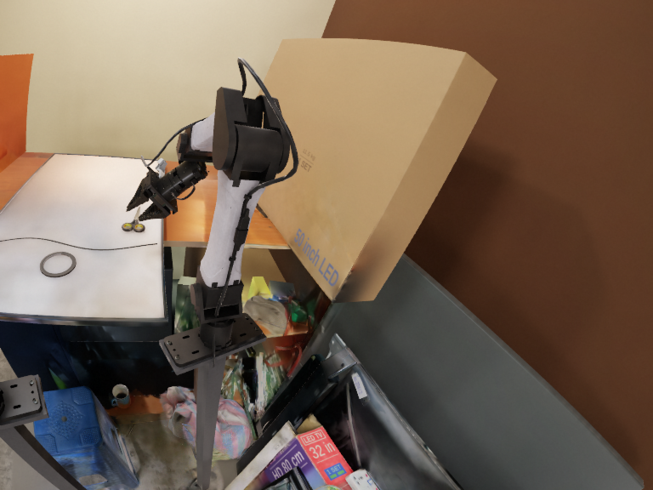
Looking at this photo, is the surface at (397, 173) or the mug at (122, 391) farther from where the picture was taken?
The mug at (122, 391), I'd say.
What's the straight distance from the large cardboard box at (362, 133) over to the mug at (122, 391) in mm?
The distance is about 1608 mm.
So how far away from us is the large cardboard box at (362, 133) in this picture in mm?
It's 787 mm away.
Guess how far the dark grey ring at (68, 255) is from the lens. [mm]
Depth: 553 mm.
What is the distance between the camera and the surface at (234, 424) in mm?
Roughly 1230 mm from the viewpoint.
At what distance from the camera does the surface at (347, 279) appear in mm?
796 mm from the camera.
